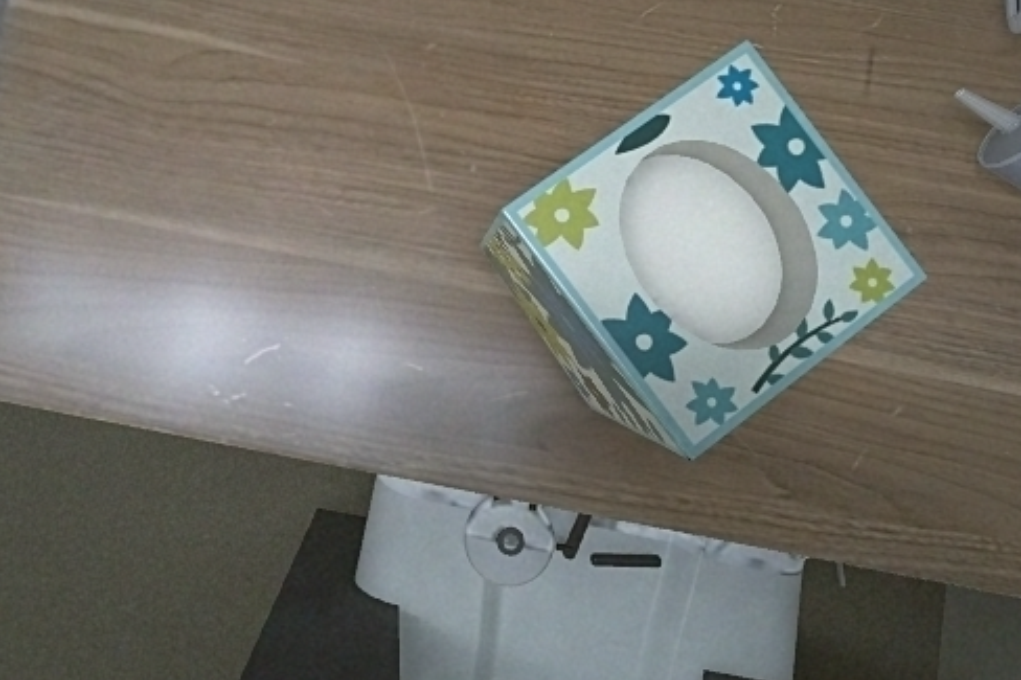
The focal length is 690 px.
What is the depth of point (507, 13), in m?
0.391
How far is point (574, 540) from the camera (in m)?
0.819
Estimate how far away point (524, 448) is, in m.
0.366
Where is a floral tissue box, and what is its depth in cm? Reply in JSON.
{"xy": [664, 227], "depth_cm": 27.1}
